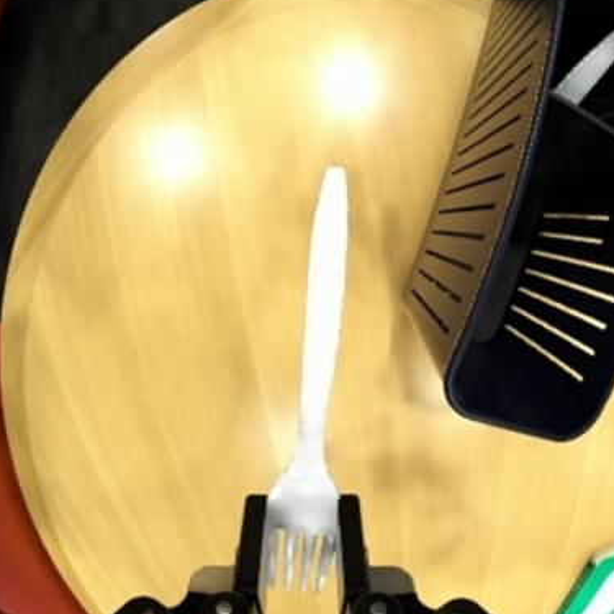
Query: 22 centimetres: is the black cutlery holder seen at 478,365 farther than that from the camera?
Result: no
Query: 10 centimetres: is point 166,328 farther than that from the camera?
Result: yes
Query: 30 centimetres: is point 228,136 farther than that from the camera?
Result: no
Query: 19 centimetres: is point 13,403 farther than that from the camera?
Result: yes
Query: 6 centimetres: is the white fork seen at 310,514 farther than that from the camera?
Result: yes
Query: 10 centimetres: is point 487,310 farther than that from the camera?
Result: yes
